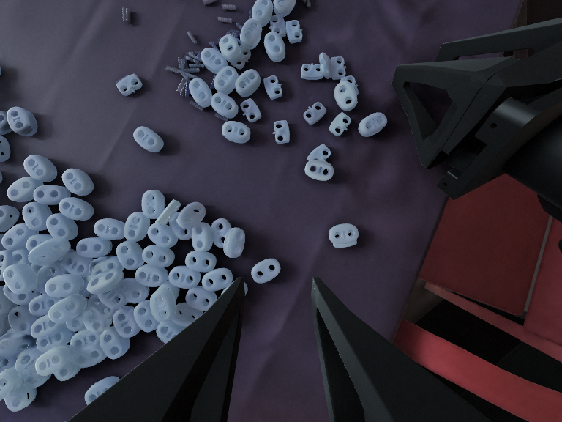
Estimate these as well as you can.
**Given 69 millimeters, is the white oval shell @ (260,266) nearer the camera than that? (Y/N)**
N

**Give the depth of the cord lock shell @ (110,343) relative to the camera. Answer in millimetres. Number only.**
144

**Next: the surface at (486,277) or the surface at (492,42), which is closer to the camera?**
surface at (492,42)

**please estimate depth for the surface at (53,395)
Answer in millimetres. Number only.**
148

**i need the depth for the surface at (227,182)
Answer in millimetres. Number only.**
161

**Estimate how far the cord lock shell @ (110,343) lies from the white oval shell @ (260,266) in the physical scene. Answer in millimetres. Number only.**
120

